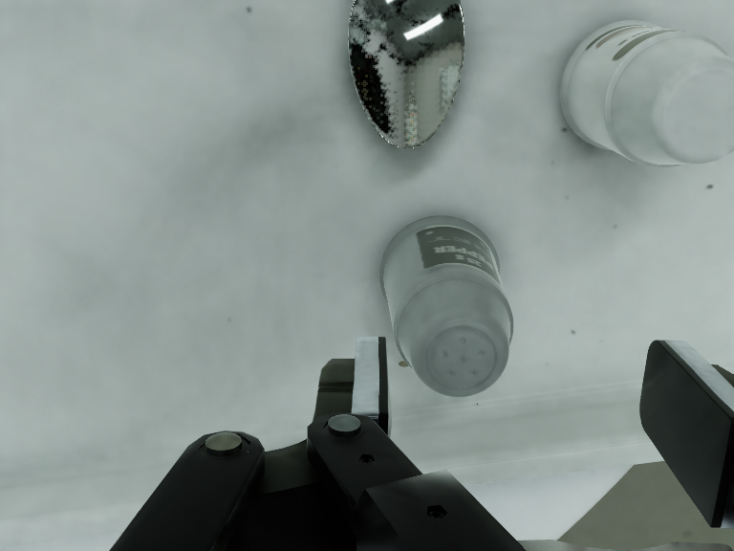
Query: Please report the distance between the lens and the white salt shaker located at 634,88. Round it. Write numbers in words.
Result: Twenty centimetres.
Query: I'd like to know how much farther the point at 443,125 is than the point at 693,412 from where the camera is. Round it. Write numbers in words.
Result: Twelve centimetres.
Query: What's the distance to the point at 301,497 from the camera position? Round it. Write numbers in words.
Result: Eleven centimetres.
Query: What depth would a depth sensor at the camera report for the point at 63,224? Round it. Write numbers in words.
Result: Twenty-seven centimetres.
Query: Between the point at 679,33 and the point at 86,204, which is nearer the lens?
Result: The point at 679,33.
